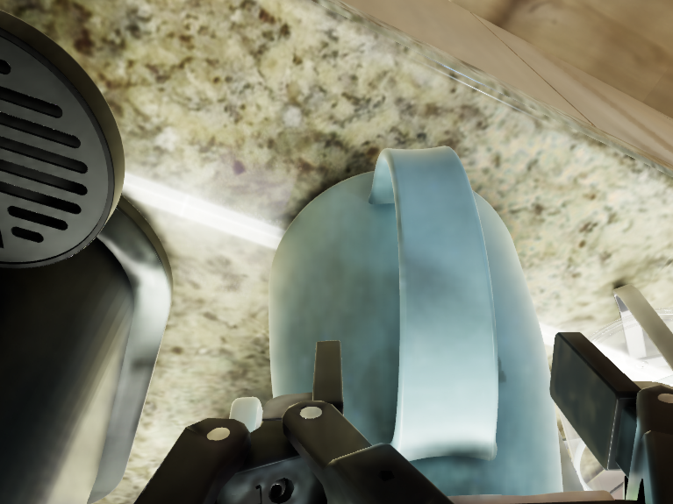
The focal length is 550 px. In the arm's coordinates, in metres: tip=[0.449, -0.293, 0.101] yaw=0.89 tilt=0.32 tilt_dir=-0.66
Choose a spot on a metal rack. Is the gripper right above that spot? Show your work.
Metal rack: at (672, 350)
Spot straight below the gripper: (416, 251)
Error right in the picture ≈ 0.127 m
Error up in the picture ≈ -0.065 m
Picture right, in the arm's axes = (cos(yaw), sin(yaw)) = (cos(0.89), sin(0.89)) = (0.629, 0.777)
Picture up, in the arm's axes = (-sin(yaw), cos(yaw)) = (-0.777, 0.629)
Move = error right · picture right + error up · picture up = 0.127 · (0.629, 0.777) + (-0.065) · (-0.777, 0.629) = (0.130, 0.058) m
Target = tip + move = (0.449, -0.293) + (0.130, 0.058) = (0.579, -0.235) m
Distance to move = √(0.130² + 0.058²) = 0.142 m
Lined up (within 0.02 m)? 0.142 ≥ 0.02, so no
